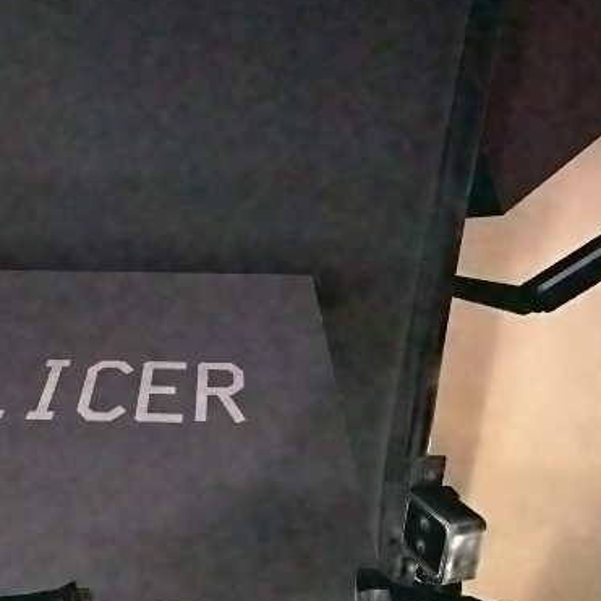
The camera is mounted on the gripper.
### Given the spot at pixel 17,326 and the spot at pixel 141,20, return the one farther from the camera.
the spot at pixel 141,20

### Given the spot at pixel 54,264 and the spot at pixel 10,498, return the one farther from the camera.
the spot at pixel 54,264

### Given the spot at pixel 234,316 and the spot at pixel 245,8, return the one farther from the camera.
the spot at pixel 245,8

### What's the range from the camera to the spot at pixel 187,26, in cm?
28.5 centimeters

